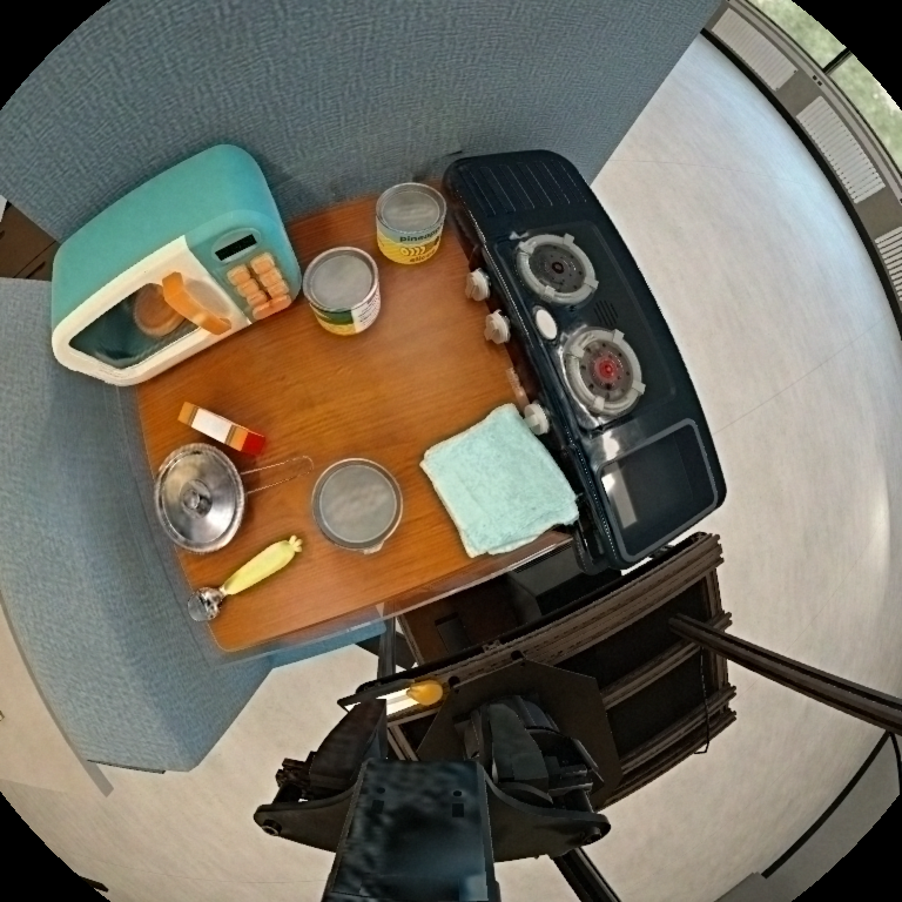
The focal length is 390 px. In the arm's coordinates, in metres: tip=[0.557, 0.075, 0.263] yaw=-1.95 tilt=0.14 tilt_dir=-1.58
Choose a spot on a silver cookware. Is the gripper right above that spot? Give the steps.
Silver cookware: at (199, 479)
Going straight down, the gripper lands at: (412, 587)
Gap right in the picture ≈ -0.195 m
Gap up in the picture ≈ 0.099 m
Picture right, in the arm's axes = (cos(yaw), sin(yaw)) = (cos(-1.95), sin(-1.95)) = (-0.370, -0.929)
Picture up, in the arm's axes = (-sin(yaw), cos(yaw)) = (0.929, -0.370)
Move = gap right × picture right + gap up × picture up = -0.195 × (-0.370, -0.929) + 0.099 × (0.929, -0.370) = (0.164, 0.145) m
Goal = tip + move = (0.557, 0.075) + (0.164, 0.145) = (0.721, 0.220) m
Length of the move = √(0.164² + 0.145²) = 0.219 m
Lined up (within 0.02 m)? 0.219 ≥ 0.02, so no
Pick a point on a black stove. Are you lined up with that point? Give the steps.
Black stove: at (600, 352)
Going straight down, the gripper lands at: (412, 587)
Gap right in the picture ≈ 0.174 m
Gap up in the picture ≈ 0.219 m
Picture right, in the arm's axes = (cos(yaw), sin(yaw)) = (cos(-1.95), sin(-1.95)) = (-0.370, -0.929)
Picture up, in the arm's axes = (-sin(yaw), cos(yaw)) = (0.929, -0.370)
Move = gap right × picture right + gap up × picture up = 0.174 × (-0.370, -0.929) + 0.219 × (0.929, -0.370) = (0.139, -0.243) m
Goal = tip + move = (0.557, 0.075) + (0.139, -0.243) = (0.696, -0.168) m
Length of the move = √(0.139² + (-0.243)²) = 0.280 m
Lined up (within 0.02 m)? 0.280 ≥ 0.02, so no
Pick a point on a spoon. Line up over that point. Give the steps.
Spoon: at (274, 560)
Going straight down, the gripper lands at: (412, 587)
Gap right in the picture ≈ -0.124 m
Gap up in the picture ≈ 0.028 m
Picture right, in the arm's axes = (cos(yaw), sin(yaw)) = (cos(-1.95), sin(-1.95)) = (-0.370, -0.929)
Picture up, in the arm's axes = (-sin(yaw), cos(yaw)) = (0.929, -0.370)
Move = gap right × picture right + gap up × picture up = -0.124 × (-0.370, -0.929) + 0.028 × (0.929, -0.370) = (0.072, 0.105) m
Goal = tip + move = (0.557, 0.075) + (0.072, 0.105) = (0.629, 0.180) m
Length of the move = √(0.072² + 0.105²) = 0.127 m
Already lined up (within 0.02 m)? 0.127 ≥ 0.02, so no
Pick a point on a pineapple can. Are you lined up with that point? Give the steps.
Pineapple can: at (412, 237)
Going straight down, the gripper lands at: (412, 587)
Gap right in the picture ≈ -0.005 m
Gap up in the picture ≈ 0.322 m
Picture right, in the arm's axes = (cos(yaw), sin(yaw)) = (cos(-1.95), sin(-1.95)) = (-0.370, -0.929)
Picture up, in the arm's axes = (-sin(yaw), cos(yaw)) = (0.929, -0.370)
Move = gap right × picture right + gap up × picture up = -0.005 × (-0.370, -0.929) + 0.322 × (0.929, -0.370) = (0.301, -0.114) m
Goal = tip + move = (0.557, 0.075) + (0.301, -0.114) = (0.858, -0.039) m
Length of the move = √(0.301² + (-0.114)²) = 0.322 m
Lined up (within 0.02 m)? 0.322 ≥ 0.02, so no
